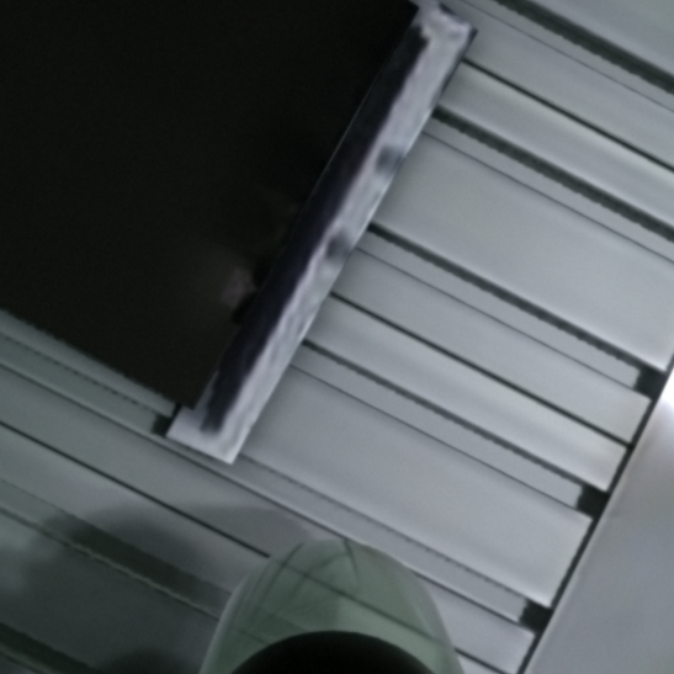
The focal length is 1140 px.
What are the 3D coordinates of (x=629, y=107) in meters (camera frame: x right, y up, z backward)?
(0.098, 0.076, -0.391)

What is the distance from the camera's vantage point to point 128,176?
0.376m

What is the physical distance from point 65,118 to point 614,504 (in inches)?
8.76

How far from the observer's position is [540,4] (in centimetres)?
39.1

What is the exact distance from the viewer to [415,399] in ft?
1.318

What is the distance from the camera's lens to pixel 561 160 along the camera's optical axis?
15.38 inches

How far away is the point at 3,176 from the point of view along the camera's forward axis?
0.376 meters

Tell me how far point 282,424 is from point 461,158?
0.108 meters

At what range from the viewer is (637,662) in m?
0.384

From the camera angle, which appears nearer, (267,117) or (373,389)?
(267,117)

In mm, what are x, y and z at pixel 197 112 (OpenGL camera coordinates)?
(-45, 72, -377)

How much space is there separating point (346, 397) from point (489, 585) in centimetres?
8.6

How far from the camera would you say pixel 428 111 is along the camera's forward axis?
383 millimetres

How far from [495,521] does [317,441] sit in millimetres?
68

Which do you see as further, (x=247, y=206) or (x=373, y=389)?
(x=373, y=389)

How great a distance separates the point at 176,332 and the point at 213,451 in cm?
4.2

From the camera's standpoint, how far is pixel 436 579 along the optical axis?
0.401 meters

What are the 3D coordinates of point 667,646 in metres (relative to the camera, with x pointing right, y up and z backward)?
(0.114, -0.106, -0.384)

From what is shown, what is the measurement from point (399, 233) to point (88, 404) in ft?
0.408

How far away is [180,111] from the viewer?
0.377m
